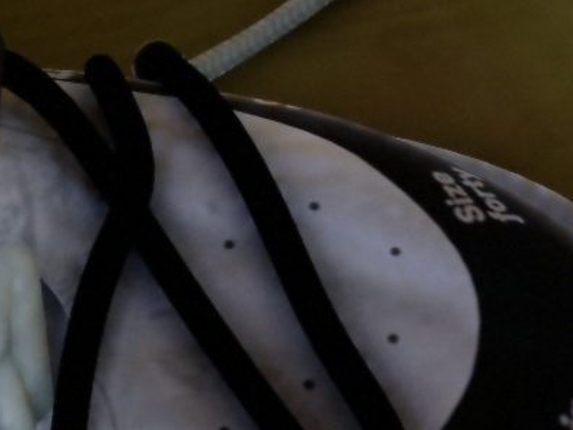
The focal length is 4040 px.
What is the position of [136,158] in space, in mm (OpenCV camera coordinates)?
(-20, -7, 530)

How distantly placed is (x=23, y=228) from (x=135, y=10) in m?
0.09

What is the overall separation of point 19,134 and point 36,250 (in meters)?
0.02

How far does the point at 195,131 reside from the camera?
0.54 meters

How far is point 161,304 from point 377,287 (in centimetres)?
2.8

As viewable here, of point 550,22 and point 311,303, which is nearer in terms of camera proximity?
point 311,303

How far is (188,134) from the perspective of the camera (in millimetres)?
541

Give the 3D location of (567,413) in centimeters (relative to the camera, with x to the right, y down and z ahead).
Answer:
(3.7, 2.6, 52.5)

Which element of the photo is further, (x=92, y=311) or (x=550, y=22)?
(x=550, y=22)

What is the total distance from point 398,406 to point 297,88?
3.75 inches

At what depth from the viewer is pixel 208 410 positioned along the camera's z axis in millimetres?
524

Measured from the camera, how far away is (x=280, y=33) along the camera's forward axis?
1.993ft

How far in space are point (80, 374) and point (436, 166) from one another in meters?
0.06

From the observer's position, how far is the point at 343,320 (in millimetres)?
526

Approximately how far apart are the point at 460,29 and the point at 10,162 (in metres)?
0.10

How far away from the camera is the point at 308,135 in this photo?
542mm

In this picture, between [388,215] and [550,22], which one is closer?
[388,215]

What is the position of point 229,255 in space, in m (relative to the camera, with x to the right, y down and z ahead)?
(-0.007, 0.005, 0.530)

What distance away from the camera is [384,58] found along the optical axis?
60.7 centimetres

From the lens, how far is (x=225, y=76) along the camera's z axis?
0.61 meters

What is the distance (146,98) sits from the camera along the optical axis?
0.55 metres
